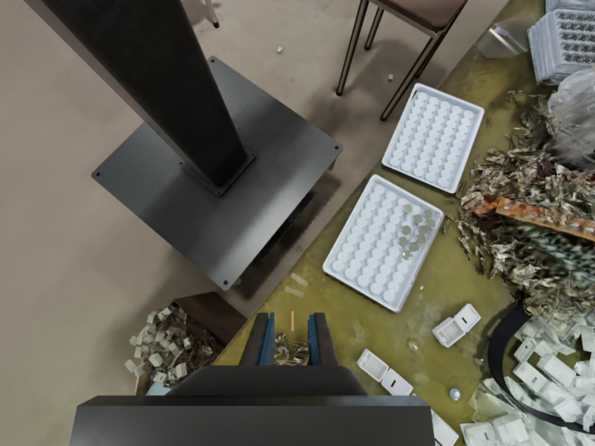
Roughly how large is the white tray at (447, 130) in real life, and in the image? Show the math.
Actual size: about 9.5 cm
Edges: (398, 123), (470, 151)
Size in pixels = sqrt((470 - 398)^2 + (151 - 123)^2) = 77 px
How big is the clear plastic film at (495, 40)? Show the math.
Actual size: about 7.9 cm
Edges: (477, 45), (528, 33)
Size in pixels = sqrt((528 - 477)^2 + (45 - 33)^2) = 52 px
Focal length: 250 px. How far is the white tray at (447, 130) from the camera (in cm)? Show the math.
Distance from the camera = focal length * actual size / size in pixels = 250 * 9.5 / 77 = 30.8 cm
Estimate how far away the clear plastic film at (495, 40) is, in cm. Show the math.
Distance from the camera = focal length * actual size / size in pixels = 250 * 7.9 / 52 = 38.0 cm
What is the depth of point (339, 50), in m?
1.196
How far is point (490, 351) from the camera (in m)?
0.261
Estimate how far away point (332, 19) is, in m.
1.234
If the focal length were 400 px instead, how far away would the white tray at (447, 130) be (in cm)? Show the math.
Distance from the camera = focal length * actual size / size in pixels = 400 * 9.5 / 77 = 49.4 cm
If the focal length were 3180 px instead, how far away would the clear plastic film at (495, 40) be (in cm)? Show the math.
Distance from the camera = focal length * actual size / size in pixels = 3180 * 7.9 / 52 = 483.1 cm
